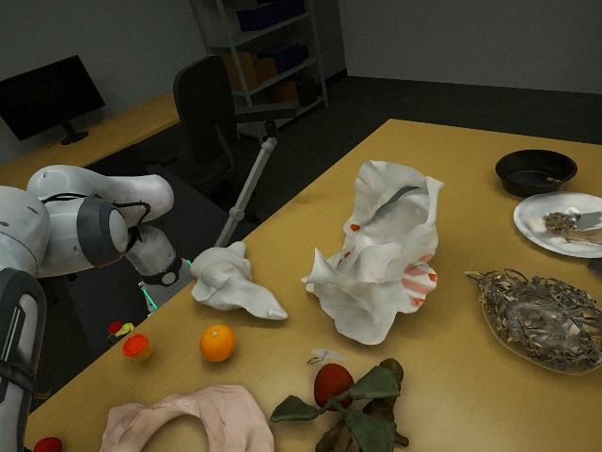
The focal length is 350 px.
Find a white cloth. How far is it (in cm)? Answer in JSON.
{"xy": [235, 289], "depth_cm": 79.2}
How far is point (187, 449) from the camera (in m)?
0.61
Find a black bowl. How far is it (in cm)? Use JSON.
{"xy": [518, 173], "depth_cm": 99.6}
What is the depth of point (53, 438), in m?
0.65
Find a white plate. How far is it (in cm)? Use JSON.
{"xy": [575, 229], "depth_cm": 78.7}
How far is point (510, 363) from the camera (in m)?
0.61
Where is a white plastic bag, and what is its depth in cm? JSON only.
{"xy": [360, 274], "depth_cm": 80.2}
